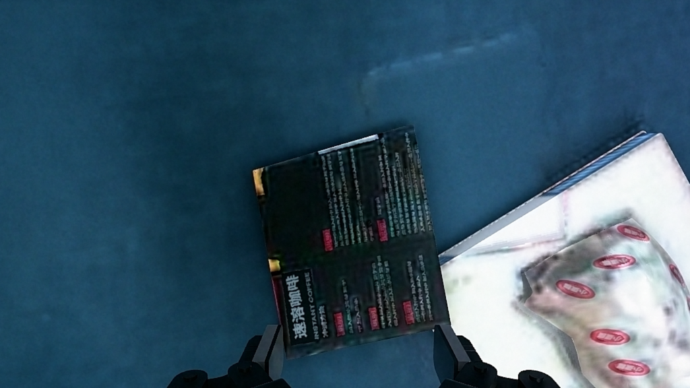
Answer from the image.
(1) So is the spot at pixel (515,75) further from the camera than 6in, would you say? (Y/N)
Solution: Y.
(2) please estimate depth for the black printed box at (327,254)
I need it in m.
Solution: Somewhere near 0.303m.
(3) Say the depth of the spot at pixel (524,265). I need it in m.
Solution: Estimated at 0.306m.
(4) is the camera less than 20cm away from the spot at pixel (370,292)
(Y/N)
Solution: N.
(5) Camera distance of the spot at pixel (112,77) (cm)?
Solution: Looks like 31.3cm.
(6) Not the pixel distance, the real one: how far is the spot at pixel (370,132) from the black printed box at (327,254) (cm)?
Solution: Estimated: 9.3cm.
